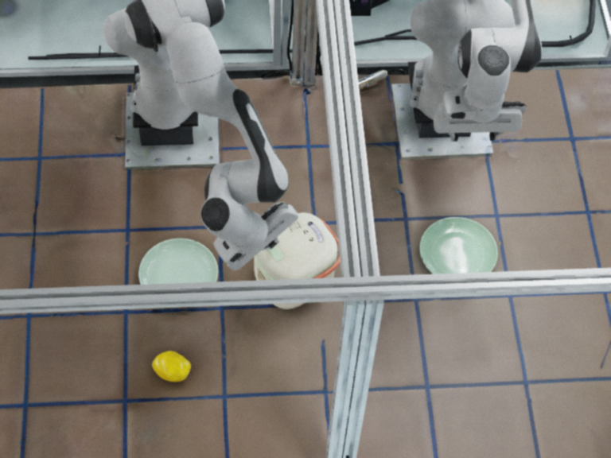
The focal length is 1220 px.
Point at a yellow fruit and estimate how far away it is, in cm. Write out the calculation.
Pixel: (165, 361)
Edge pixels: (155, 357), (186, 375)
Size in pixels = sqrt((186 - 155)^2 + (375 - 357)^2) = 36 px
Physical size ≈ 8.9 cm
Distance = focal length * physical size / size in pixels = 1220 * 8.9 / 36 = 301.6 cm
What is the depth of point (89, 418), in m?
2.88
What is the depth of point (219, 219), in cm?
262.6
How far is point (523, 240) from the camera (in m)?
3.17
